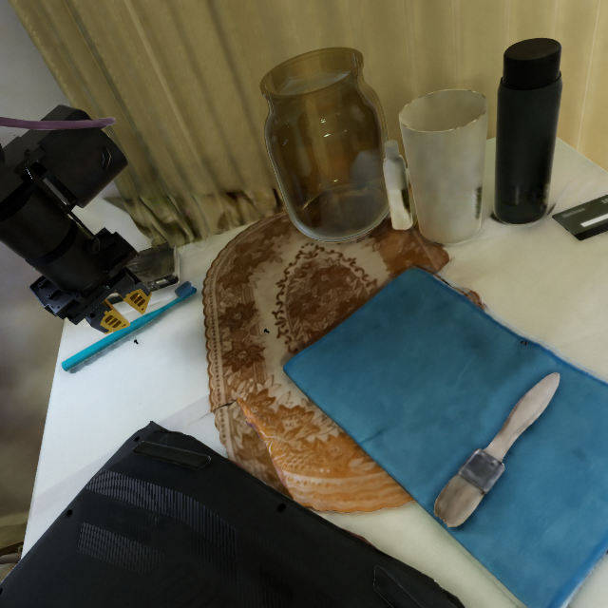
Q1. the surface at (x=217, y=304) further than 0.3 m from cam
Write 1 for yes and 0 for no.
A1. 1

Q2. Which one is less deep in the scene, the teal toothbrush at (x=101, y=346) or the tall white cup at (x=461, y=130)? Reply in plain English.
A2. I'd say the tall white cup.

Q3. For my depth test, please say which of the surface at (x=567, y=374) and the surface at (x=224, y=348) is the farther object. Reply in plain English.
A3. I think the surface at (x=224, y=348).

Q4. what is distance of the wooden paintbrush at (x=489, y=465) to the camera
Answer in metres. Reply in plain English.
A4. It's 0.385 m away.

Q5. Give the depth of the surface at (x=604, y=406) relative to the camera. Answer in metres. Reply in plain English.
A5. The camera is 0.403 m from the surface at (x=604, y=406).

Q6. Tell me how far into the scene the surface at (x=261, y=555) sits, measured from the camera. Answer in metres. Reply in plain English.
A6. That's 0.371 m.

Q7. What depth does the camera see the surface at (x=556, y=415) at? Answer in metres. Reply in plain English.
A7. 0.408 m from the camera.

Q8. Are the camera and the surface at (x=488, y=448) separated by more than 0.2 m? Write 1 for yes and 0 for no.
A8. 1

